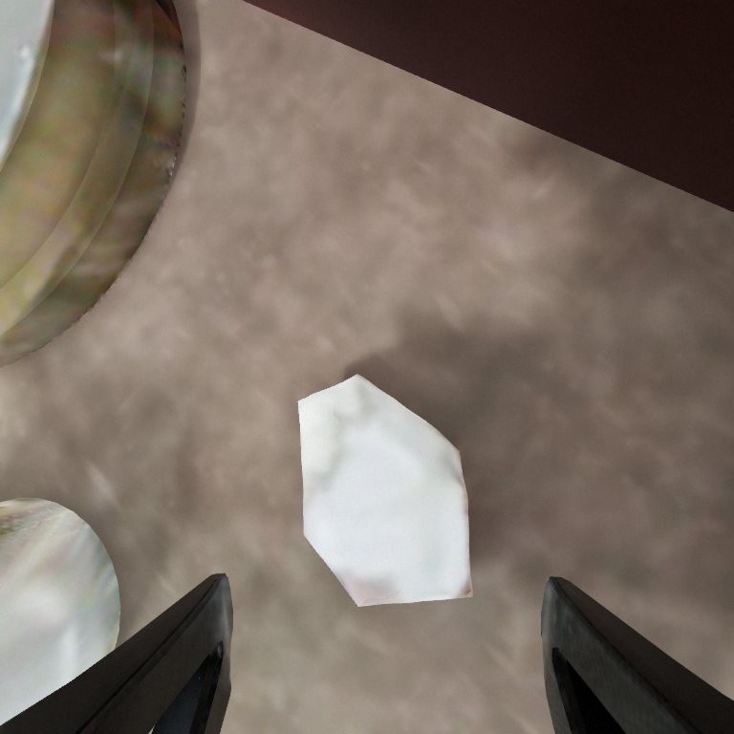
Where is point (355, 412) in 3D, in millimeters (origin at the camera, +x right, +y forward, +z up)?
(-3, 110, -12)

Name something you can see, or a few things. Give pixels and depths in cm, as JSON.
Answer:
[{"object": "crumpled paper", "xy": [367, 507], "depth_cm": 10.3}]

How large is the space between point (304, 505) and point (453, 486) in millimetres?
40

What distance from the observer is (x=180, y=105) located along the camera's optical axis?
154mm

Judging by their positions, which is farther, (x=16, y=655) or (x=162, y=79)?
(x=162, y=79)

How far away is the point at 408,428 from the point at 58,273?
0.125 metres

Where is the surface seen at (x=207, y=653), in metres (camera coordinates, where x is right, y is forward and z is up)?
(-0.028, 0.076, -0.050)

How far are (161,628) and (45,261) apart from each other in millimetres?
128

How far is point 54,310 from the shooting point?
0.490 feet

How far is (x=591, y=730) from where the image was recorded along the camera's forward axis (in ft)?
0.237

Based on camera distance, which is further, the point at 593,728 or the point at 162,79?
the point at 162,79

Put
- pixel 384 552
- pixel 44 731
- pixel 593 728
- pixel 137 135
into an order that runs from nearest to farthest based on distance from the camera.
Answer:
pixel 44 731
pixel 593 728
pixel 384 552
pixel 137 135

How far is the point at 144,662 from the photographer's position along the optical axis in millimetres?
61

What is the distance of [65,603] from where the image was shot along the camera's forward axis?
0.131 meters

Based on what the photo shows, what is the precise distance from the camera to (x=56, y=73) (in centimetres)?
12.2

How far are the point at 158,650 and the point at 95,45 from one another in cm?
16.5

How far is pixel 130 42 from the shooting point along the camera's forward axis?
0.461 ft

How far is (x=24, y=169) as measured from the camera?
12.4 centimetres
